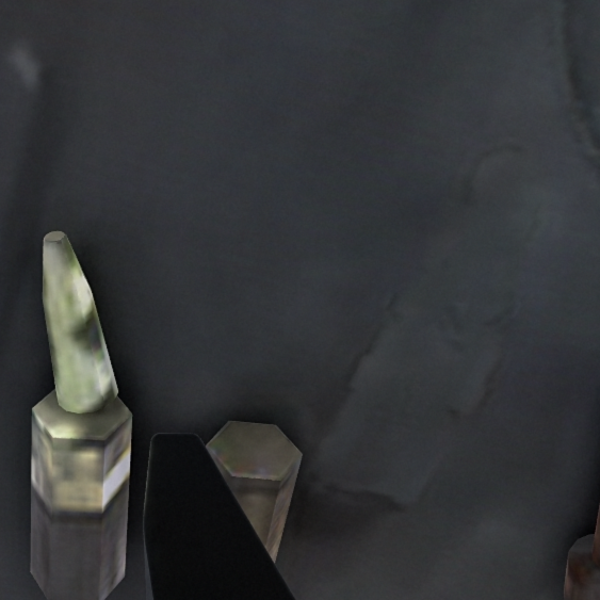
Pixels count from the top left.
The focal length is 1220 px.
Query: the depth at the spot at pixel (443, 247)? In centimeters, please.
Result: 11.6
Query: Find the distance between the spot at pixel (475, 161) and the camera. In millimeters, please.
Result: 111
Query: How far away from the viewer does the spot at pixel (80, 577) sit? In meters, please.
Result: 0.124
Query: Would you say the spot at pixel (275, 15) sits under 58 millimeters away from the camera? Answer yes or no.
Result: no
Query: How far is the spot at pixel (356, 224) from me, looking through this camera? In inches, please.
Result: 4.5
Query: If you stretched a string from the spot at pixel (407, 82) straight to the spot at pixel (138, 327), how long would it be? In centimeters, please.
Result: 3.5
